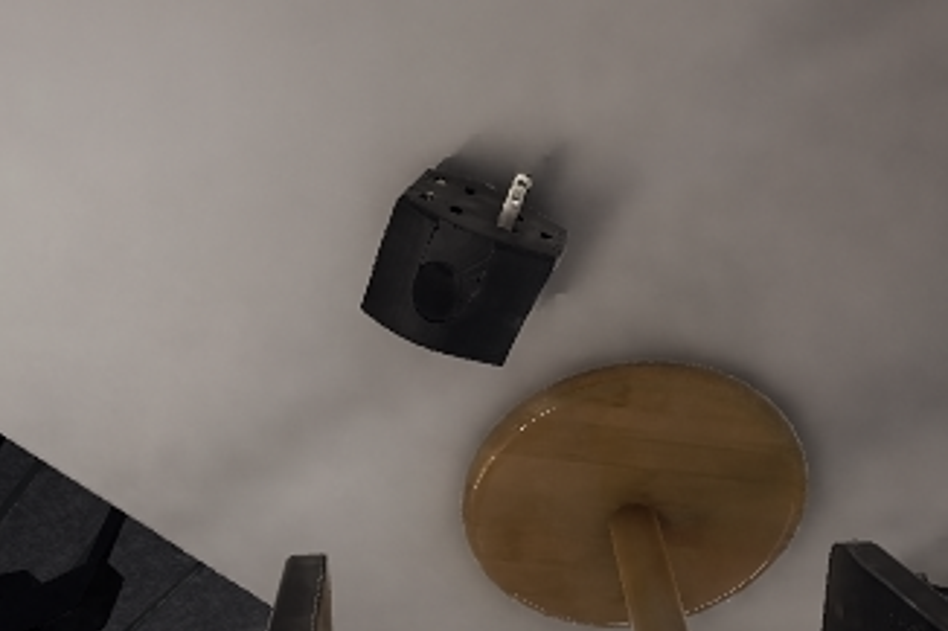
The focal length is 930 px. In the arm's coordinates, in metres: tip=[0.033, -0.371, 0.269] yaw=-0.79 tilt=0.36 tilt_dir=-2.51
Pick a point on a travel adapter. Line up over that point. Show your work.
Travel adapter: pixel (472, 254)
Where the gripper would land: (498, 141)
Offset right in the picture ≈ -0.011 m
Offset up in the picture ≈ -0.022 m
Picture right, in the arm's axes = (cos(yaw), sin(yaw)) = (cos(-0.79), sin(-0.79)) = (0.704, -0.710)
Picture up, in the arm's axes = (-sin(yaw), cos(yaw)) = (0.710, 0.704)
Move = offset right × picture right + offset up × picture up = -0.011 × (0.704, -0.710) + (-0.022) × (0.710, 0.704) = (-0.023, -0.008) m
Target = tip + move = (0.033, -0.371) + (-0.023, -0.008) = (0.010, -0.379) m
Distance to move = √((-0.023)² + (-0.008)²) = 0.024 m
Lined up already (within 0.02 m)? 0.024 ≥ 0.02, so no
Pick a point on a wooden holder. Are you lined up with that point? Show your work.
Wooden holder: pixel (652, 539)
Where the gripper would land: (498, 141)
Offset right in the picture ≈ 0.077 m
Offset up in the picture ≈ -0.171 m
Picture right, in the arm's axes = (cos(yaw), sin(yaw)) = (cos(-0.79), sin(-0.79)) = (0.704, -0.710)
Picture up, in the arm's axes = (-sin(yaw), cos(yaw)) = (0.710, 0.704)
Move = offset right × picture right + offset up × picture up = 0.077 × (0.704, -0.710) + (-0.171) × (0.710, 0.704) = (-0.067, -0.175) m
Target = tip + move = (0.033, -0.371) + (-0.067, -0.175) = (-0.034, -0.546) m
Distance to move = √((-0.067)² + (-0.175)²) = 0.187 m
Lined up (within 0.02 m)? 0.187 ≥ 0.02, so no
